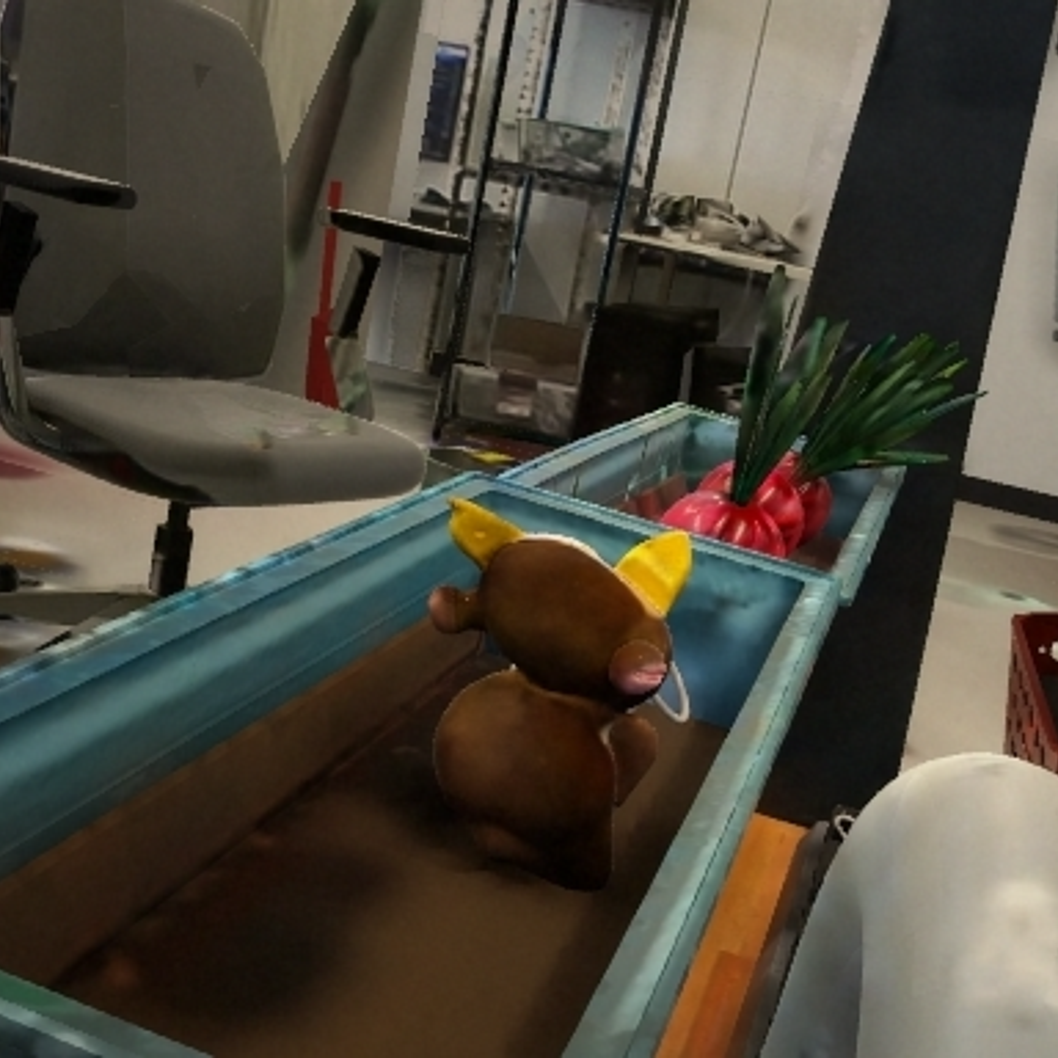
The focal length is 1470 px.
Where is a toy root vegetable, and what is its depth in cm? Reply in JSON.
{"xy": [783, 389], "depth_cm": 42.0}
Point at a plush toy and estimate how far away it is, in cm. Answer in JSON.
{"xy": [533, 723], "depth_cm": 26.1}
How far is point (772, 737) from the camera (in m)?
0.246
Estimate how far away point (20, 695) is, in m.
0.199
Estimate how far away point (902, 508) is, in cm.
62.3
